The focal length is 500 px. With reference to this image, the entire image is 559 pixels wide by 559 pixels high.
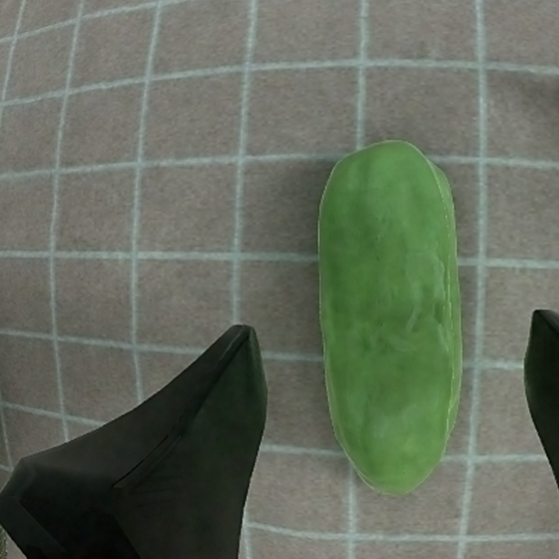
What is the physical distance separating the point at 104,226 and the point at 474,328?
16.2 centimetres

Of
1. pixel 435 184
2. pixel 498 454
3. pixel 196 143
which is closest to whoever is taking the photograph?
pixel 435 184

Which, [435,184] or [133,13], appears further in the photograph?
[133,13]

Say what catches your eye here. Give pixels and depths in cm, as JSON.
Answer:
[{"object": "light green cucumber", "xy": [411, 327], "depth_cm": 13.8}]

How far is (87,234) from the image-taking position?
8.48 inches

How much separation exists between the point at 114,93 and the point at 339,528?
21.6 centimetres

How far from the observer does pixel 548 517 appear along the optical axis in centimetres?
16.8

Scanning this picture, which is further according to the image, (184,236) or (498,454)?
(184,236)

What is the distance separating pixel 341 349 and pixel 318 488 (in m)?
0.080

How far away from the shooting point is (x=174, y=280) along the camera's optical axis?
0.672ft

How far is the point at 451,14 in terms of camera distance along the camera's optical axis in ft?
0.563

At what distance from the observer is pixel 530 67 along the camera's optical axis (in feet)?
0.539

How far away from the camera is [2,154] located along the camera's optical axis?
0.230 metres

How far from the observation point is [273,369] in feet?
0.642

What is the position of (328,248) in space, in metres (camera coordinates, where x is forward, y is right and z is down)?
(0.148, 0.015, -0.009)

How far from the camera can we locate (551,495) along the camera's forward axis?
0.168 m

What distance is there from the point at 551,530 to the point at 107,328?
213mm

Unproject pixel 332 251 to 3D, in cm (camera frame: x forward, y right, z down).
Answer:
(14.6, 1.6, -0.8)
